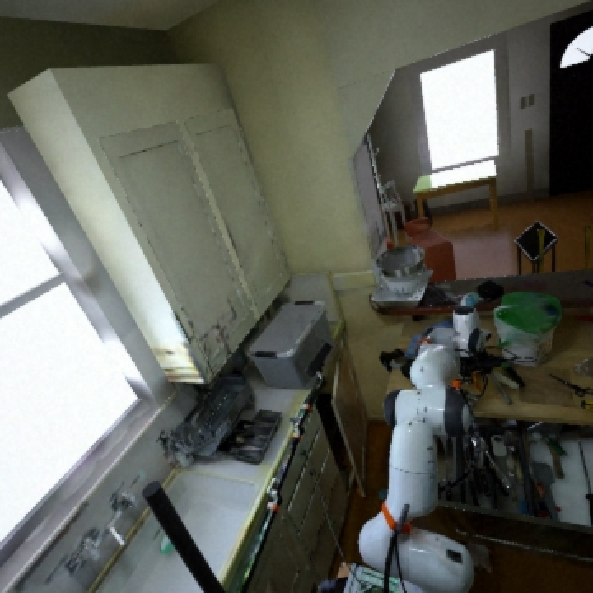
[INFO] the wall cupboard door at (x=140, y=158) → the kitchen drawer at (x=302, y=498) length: 5.1 ft
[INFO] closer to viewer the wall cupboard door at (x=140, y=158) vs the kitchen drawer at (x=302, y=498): The wall cupboard door
